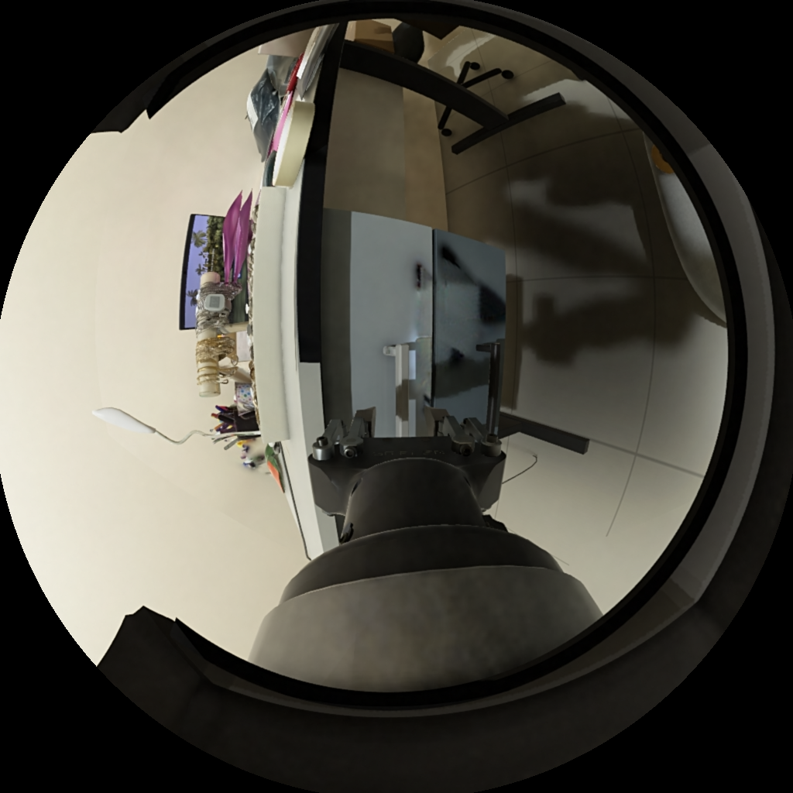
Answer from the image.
Is the beige ring tray at (267,416) to the gripper's left or to its right? Answer in a sentence. Answer: To center on the beige ring tray at (267,416), the arm must translate left.
Which is in closer range of the fingertips, the spot at (275,196) or the spot at (200,356)? Answer in a sentence. Answer: Between the spot at (275,196) and the spot at (200,356), the end effector is closest to the spot at (275,196).
sideways + vertical offset from gripper axis to the spot at (482,417)
[cm] Answer in a sentence. Answer: Lining the jaws up with the spot at (482,417) requires a translation of 11.1 cm right and 4.2 cm down.
